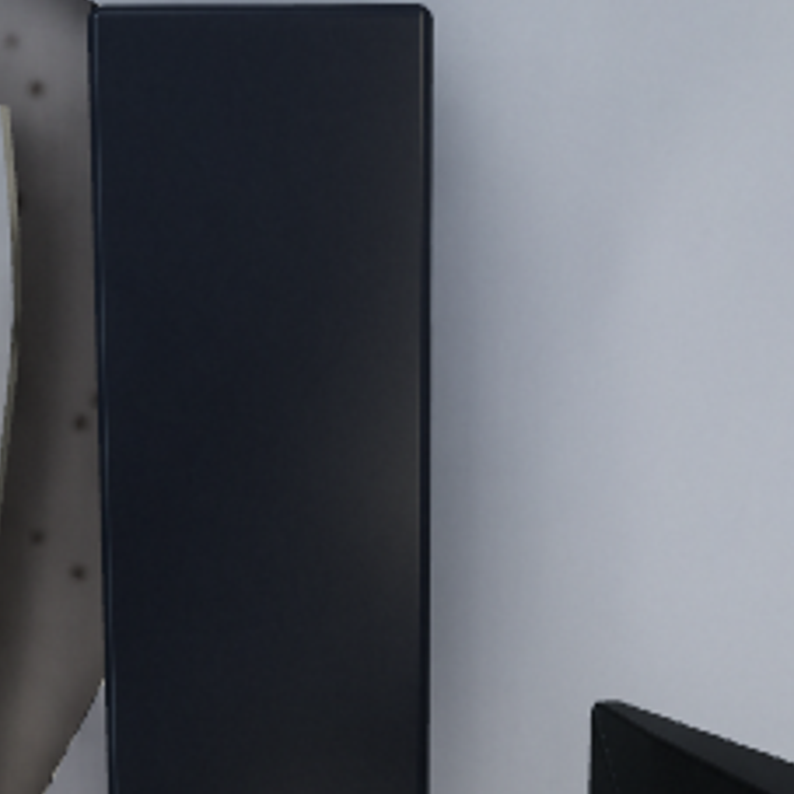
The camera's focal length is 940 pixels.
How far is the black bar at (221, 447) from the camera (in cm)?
9.6
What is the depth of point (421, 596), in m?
0.097
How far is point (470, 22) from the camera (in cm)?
11.8
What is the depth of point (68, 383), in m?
0.128
